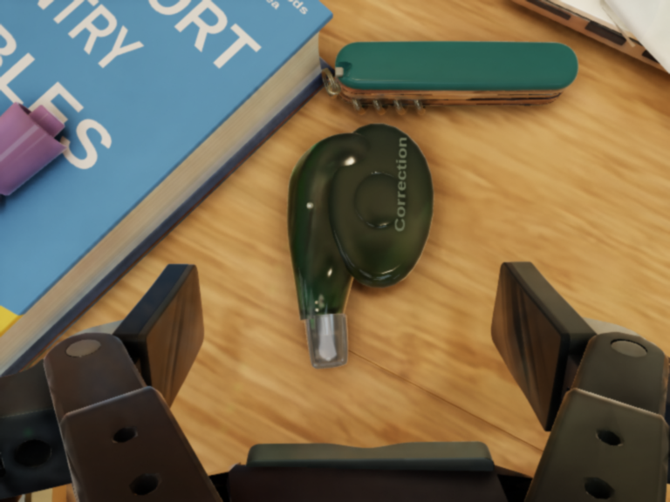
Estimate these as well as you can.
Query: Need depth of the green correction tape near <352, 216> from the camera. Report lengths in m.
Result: About 0.176 m
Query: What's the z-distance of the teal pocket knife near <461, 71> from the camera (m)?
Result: About 0.185 m
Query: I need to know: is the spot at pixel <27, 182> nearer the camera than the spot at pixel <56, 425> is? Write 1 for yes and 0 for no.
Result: 0
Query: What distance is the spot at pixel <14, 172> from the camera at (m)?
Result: About 0.153 m
